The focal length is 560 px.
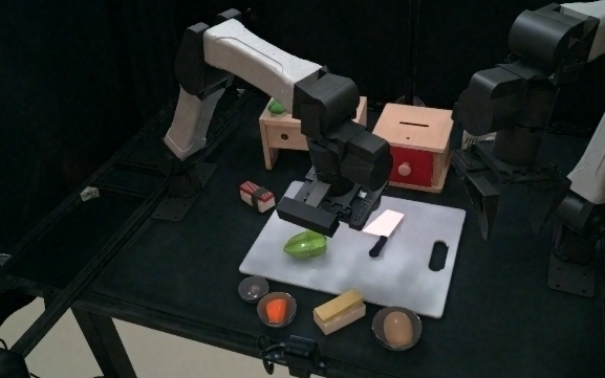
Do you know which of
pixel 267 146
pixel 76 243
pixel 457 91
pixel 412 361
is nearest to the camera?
pixel 412 361

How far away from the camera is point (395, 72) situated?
135.5cm

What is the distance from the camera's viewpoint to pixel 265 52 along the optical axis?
2.594 ft

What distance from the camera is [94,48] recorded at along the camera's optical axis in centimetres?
123.3

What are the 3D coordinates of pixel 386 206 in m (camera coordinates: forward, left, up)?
(1.107, -0.165, -0.035)

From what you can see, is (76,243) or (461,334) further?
(76,243)

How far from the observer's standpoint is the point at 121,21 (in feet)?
4.14

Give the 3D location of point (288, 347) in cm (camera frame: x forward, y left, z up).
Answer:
(81.7, 2.0, -23.0)

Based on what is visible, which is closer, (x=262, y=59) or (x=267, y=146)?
(x=262, y=59)

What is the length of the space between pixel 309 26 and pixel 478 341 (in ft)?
2.76

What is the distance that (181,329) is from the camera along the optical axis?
0.92 m

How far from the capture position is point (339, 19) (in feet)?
4.34

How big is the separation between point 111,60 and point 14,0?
0.22m

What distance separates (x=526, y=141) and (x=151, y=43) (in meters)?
0.97

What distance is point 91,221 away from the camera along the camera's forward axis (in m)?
1.15

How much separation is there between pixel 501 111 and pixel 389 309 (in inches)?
14.73

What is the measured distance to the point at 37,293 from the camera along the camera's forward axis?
1020mm
